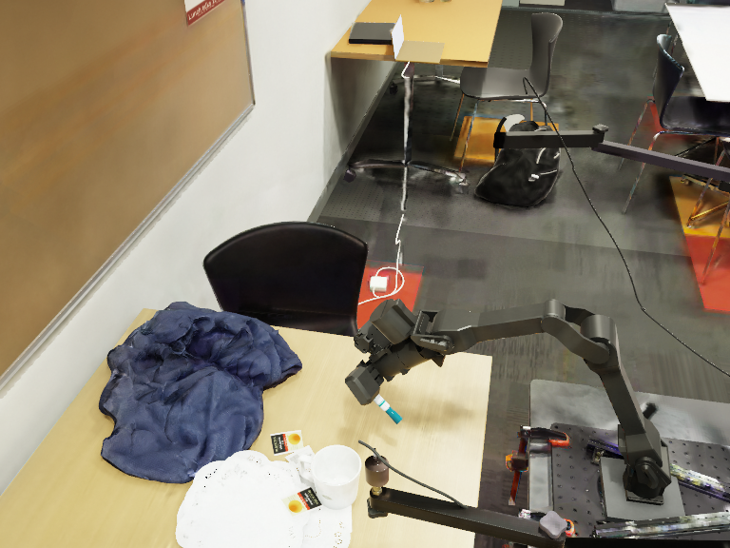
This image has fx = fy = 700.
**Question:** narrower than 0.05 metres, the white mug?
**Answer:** no

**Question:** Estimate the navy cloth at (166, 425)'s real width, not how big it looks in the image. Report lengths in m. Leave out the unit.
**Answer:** 0.36

